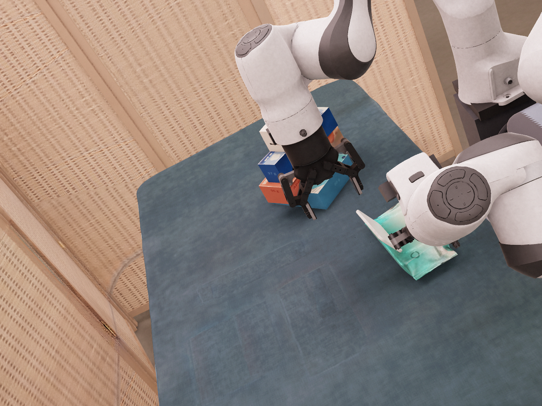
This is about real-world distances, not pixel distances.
distance from the point at (x=462, y=153) to the point at (x=255, y=78) is roughly 1.1 feet
The image puts the point at (x=123, y=322) at a depth of 8.2 feet.
A straight line from the point at (x=484, y=129) to the point at (x=123, y=322) would be 5.2 feet long.
Judging by eye, the point at (x=30, y=23) is 6.5 feet from the camera.
The distance from the point at (x=57, y=358) to the point at (x=30, y=23) is 3.3 feet.
